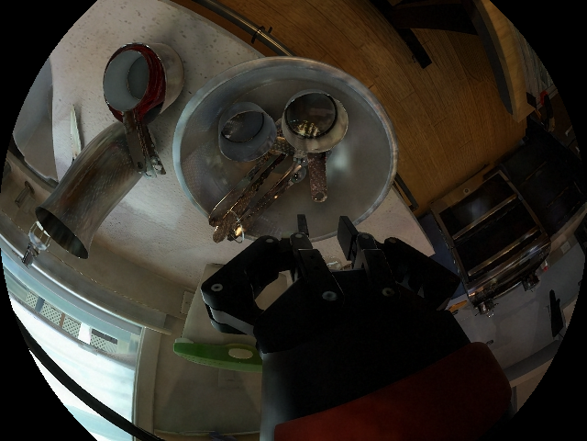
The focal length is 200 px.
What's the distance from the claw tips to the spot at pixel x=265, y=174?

approximately 8.0 cm

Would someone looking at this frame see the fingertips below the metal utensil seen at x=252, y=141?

yes

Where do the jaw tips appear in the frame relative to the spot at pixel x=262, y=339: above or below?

above

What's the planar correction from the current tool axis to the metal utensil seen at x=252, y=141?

left: 6.5 cm, then up: 7.0 cm

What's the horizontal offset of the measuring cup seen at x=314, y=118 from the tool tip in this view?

left: 0.4 cm

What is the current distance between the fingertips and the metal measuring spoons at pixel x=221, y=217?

approximately 10.4 cm

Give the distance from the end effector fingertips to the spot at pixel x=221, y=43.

approximately 19.9 cm

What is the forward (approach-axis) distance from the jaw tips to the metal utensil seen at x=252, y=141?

approximately 6.0 cm

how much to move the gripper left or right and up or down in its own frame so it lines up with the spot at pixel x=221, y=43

left: 9.2 cm, then up: 17.4 cm

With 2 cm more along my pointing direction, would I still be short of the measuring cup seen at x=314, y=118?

yes

